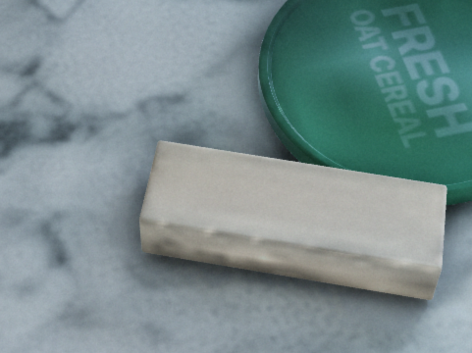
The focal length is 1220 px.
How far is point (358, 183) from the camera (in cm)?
30.2
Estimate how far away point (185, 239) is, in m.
0.30
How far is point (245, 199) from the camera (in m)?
0.30
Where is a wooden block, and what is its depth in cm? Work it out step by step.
Location: (306, 226)
Opposite edges: (145, 194), (443, 243)
Apparent size = √((443 − 145)² + (243 − 194)²) = 302 px
Physical size ≈ 7.3 cm
Depth = focal length × physical size ÷ apparent size = 1220 × 7.3 ÷ 302 = 29.5 cm
